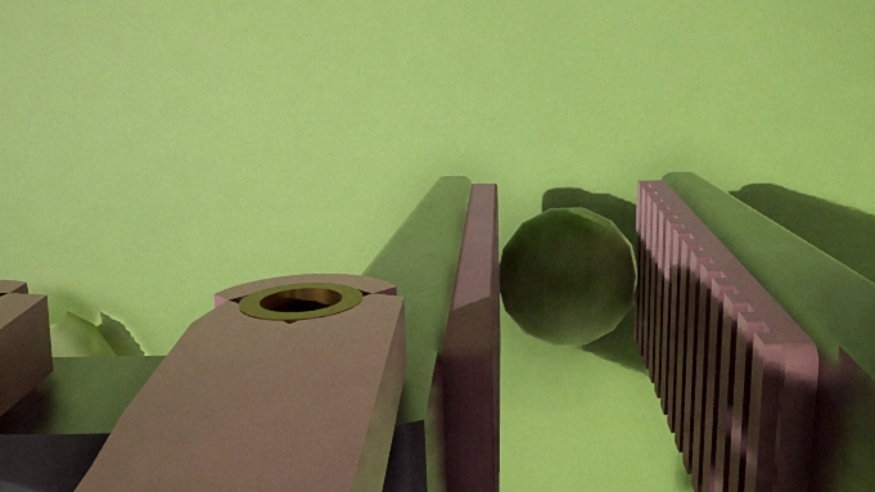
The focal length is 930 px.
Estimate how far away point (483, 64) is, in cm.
12.7
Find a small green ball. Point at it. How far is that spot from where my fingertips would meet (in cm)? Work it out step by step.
Where the fingertips would meet: pixel (568, 264), depth ~ 11.0 cm
Small green ball: pixel (586, 254), depth ~ 10.6 cm
Ahead = object depth - fingertip depth = 10.6 - 11.0 = -0.4 cm
Right of the fingertips ~ 0.2 cm
Down from the fingertips ~ -0.1 cm
Total distance = sqrt(ahead**2 + right**2 + down**2) = sqrt((-0.4)**2 + 0.2**2 + (-0.1)**2) = 0.5 cm
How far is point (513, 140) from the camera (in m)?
0.128
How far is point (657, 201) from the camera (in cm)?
9.8
